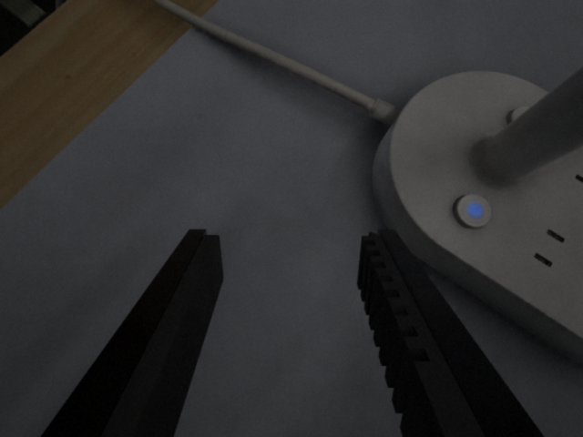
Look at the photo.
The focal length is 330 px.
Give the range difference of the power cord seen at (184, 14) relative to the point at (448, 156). 4.6 centimeters.
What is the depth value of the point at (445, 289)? 17.0 centimeters.
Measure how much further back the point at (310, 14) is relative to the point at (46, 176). 2.9 centimeters.
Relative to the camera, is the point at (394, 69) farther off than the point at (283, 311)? Yes.
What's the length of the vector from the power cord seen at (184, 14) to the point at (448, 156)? 17.1 centimeters.
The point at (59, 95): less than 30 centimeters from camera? Yes.
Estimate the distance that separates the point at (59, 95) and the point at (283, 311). 19.5 centimeters.
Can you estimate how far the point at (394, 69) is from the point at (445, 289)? 12.9 centimeters.
